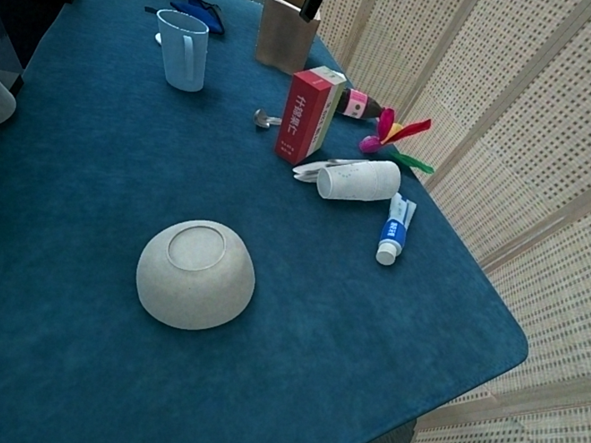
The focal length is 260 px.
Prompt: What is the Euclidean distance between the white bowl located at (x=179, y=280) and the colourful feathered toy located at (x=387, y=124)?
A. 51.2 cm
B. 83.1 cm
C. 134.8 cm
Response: A.

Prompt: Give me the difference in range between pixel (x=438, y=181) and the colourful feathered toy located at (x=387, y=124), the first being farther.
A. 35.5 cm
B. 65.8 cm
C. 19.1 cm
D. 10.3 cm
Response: B.

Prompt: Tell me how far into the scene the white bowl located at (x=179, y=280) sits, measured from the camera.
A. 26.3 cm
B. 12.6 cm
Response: A.

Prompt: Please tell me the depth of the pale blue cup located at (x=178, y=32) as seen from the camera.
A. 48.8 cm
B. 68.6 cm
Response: A.

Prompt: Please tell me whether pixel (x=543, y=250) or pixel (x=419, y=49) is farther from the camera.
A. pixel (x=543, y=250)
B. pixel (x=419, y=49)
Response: B.

